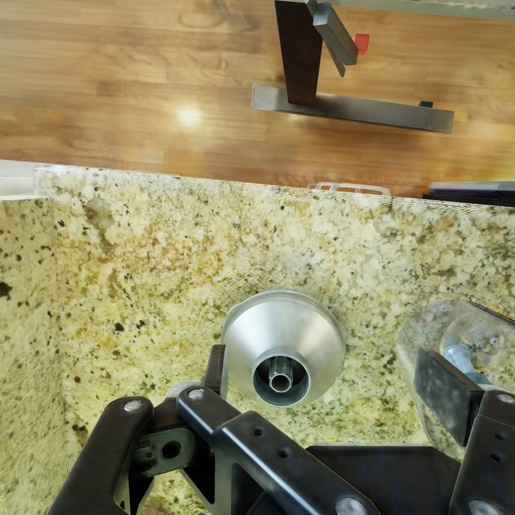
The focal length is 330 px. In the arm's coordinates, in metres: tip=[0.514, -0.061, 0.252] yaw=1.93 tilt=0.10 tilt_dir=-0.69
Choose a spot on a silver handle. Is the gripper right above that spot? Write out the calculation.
Silver handle: at (376, 188)
Spot straight below the gripper: (300, 258)
Offset right in the picture ≈ 0.100 m
Offset up in the picture ≈ 0.077 m
Picture right, in the arm's axes = (cos(yaw), sin(yaw)) = (cos(1.93), sin(1.93)) = (-0.352, 0.936)
Picture up, in the arm's axes = (-sin(yaw), cos(yaw)) = (-0.936, -0.352)
Move = offset right · picture right + offset up · picture up = 0.100 · (-0.352, 0.936) + 0.077 · (-0.936, -0.352) = (-0.107, 0.066) m
New position = tip + move = (0.514, -0.061) + (-0.107, 0.066) = (0.407, 0.005) m
Distance to move = √((-0.107)² + 0.066²) = 0.126 m
Lined up (within 0.02 m)? 0.126 ≥ 0.02, so no
